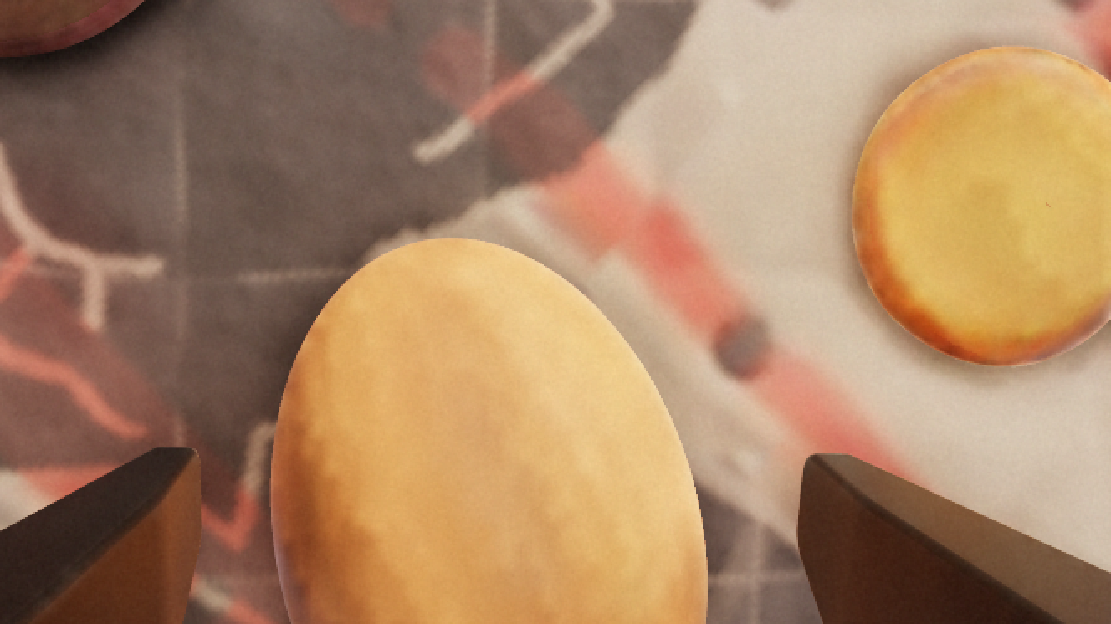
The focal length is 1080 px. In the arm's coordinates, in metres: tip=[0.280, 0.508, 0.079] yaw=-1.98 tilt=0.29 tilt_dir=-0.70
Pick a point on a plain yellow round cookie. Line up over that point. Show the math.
Plain yellow round cookie: at (1001, 126)
Going straight down, the gripper lands at: (468, 446)
Offset right in the picture ≈ 0.066 m
Offset up in the picture ≈ 0.042 m
Picture right, in the arm's axes = (cos(yaw), sin(yaw)) = (cos(-1.98), sin(-1.98)) = (-0.398, -0.917)
Picture up, in the arm's axes = (-sin(yaw), cos(yaw)) = (0.917, -0.398)
Move = offset right × picture right + offset up × picture up = 0.066 × (-0.398, -0.917) + 0.042 × (0.917, -0.398) = (0.012, -0.077) m
Target = tip + move = (0.280, 0.508) + (0.012, -0.077) = (0.292, 0.431) m
Length of the move = √(0.012² + (-0.077)²) = 0.078 m
Lined up before moving (within 0.02 m)? 0.078 ≥ 0.02, so no
